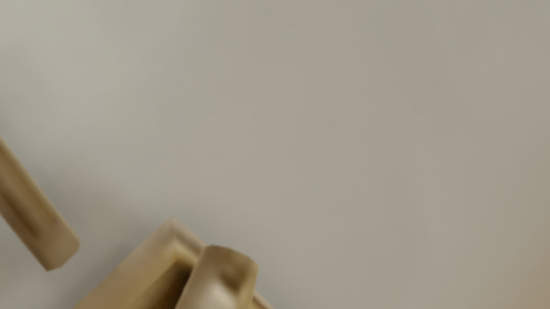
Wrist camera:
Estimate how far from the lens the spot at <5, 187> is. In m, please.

0.100 m

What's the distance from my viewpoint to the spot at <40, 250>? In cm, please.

10.3 cm

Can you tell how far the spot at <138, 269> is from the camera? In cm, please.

10.6 cm

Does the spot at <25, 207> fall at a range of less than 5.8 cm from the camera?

no

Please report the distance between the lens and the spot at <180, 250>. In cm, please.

10.3 cm

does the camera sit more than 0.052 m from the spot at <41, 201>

yes

